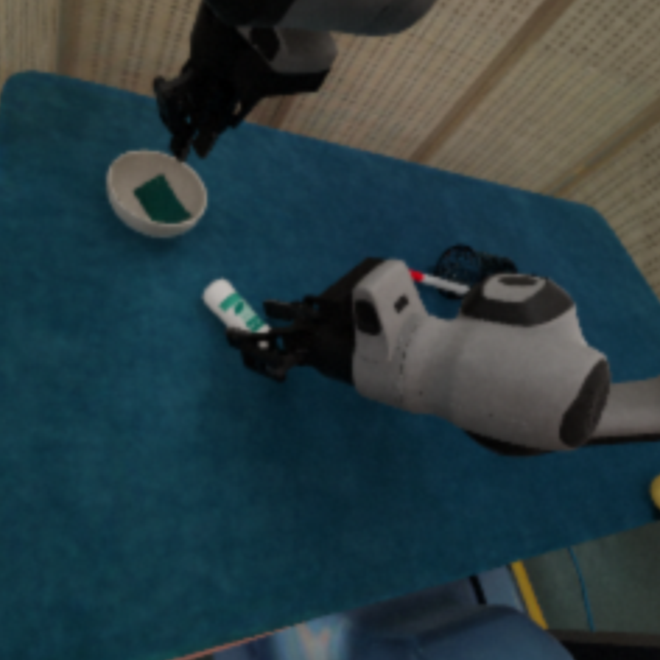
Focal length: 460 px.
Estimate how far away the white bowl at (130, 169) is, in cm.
56.4
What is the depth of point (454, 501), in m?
0.570
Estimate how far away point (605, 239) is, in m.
1.167
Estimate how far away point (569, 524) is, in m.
0.629
